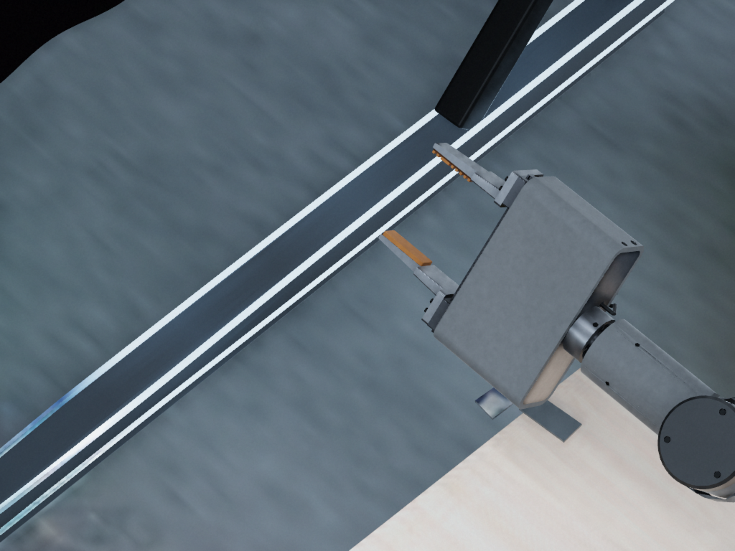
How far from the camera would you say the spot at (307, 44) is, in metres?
3.11m
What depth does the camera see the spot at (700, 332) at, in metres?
2.85m
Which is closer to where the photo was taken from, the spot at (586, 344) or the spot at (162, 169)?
the spot at (586, 344)
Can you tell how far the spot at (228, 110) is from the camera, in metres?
3.05m
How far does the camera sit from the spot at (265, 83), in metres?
3.07m
